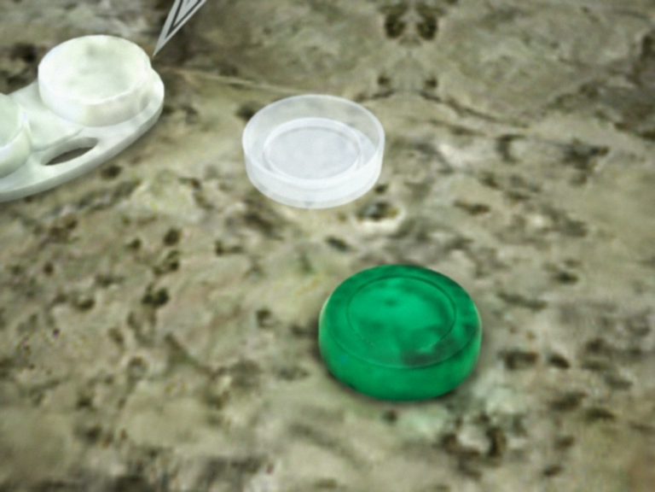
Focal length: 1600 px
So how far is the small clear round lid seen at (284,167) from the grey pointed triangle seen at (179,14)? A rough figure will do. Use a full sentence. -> Measured point to point, the small clear round lid seen at (284,167) and the grey pointed triangle seen at (179,14) are 6 cm apart.
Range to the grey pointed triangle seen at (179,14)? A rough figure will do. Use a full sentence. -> Relative to the camera, the grey pointed triangle seen at (179,14) sits at a depth of 40 cm.
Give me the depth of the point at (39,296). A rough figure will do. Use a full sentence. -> The point at (39,296) lies at roughly 34 cm from the camera.
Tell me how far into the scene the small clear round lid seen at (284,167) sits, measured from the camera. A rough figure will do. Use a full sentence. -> Measured from the camera, the small clear round lid seen at (284,167) is 37 cm away.
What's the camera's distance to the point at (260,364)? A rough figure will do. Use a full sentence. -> The camera sees the point at (260,364) at a depth of 33 cm.
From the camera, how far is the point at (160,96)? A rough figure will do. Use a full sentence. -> The range from the camera to the point at (160,96) is 38 cm.
